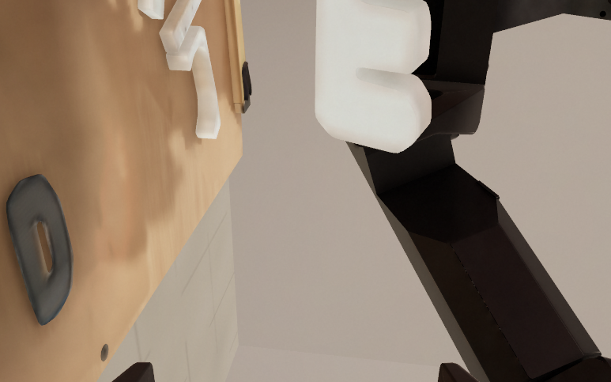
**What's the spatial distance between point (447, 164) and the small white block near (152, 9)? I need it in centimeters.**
Just about 35.4 centimeters.

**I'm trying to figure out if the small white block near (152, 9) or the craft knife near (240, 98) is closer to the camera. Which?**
I'd say the small white block.

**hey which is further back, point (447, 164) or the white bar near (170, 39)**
It's point (447, 164).

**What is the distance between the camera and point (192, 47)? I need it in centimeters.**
Close to 39.4 centimeters.

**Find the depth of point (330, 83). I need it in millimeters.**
About 190 millimeters from the camera.

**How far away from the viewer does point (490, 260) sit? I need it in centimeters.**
I'd estimate 48.8 centimeters.

